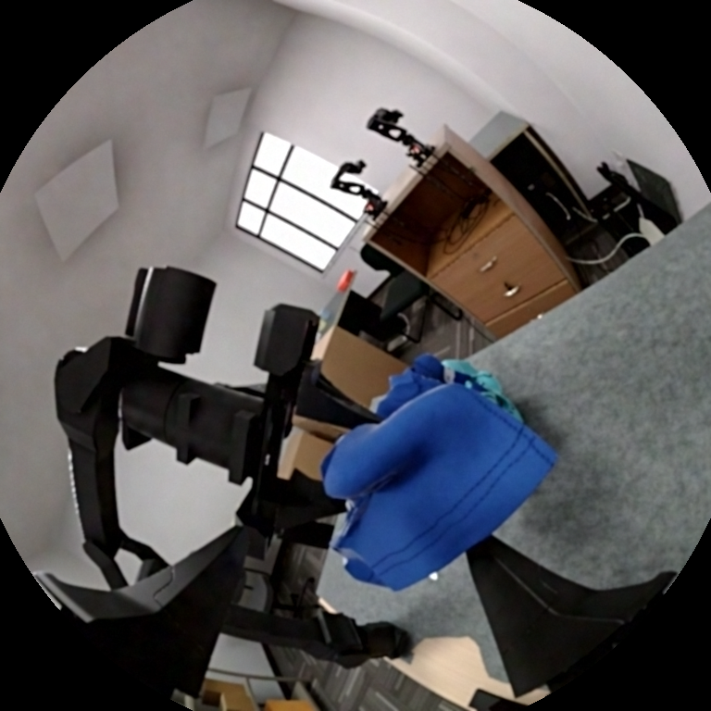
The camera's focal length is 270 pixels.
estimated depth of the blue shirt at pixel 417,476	9.2 centimetres
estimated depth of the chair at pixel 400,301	195.2 centimetres
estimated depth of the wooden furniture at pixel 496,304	115.7 centimetres
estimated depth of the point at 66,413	11.7 centimetres
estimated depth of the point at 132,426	14.8 centimetres
